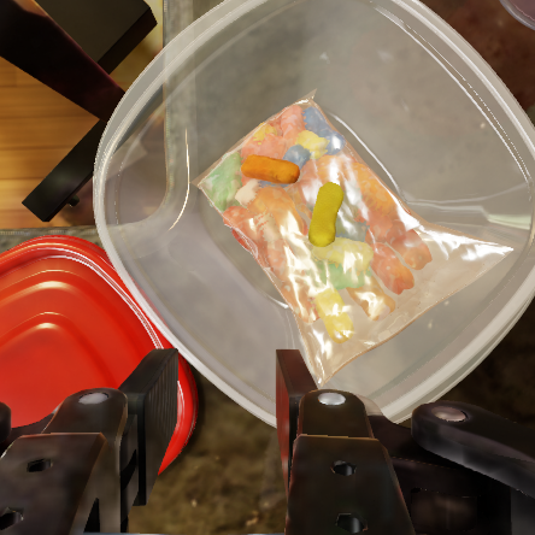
What would the small yellow cylinder at pixel x=319, y=221 measure tip to tip, in centimetres? A rough figure will do. Reply in plain English. I'd say 3 centimeters.
Guess the length of the small orange stick at pixel x=252, y=168. Answer in centimetres. A rough figure will do. Reply in plain English. Approximately 3 centimeters.
gripper aperture needed for the small yellow cylinder at pixel x=319, y=221, in centimetres? A rough figure will do. Reply in plain English. Around 1 centimeter, I'd say.
Say how far the small yellow cylinder at pixel x=319, y=221 is from the small orange stick at pixel x=252, y=168. Answer in centimetres. A rough figure will do. Reply in plain English. Approximately 4 centimeters.
Need depth of the small orange stick at pixel x=252, y=168 from the camera. Answer in centimetres. A rough figure will do. Reply in plain English. Roughly 21 centimeters.
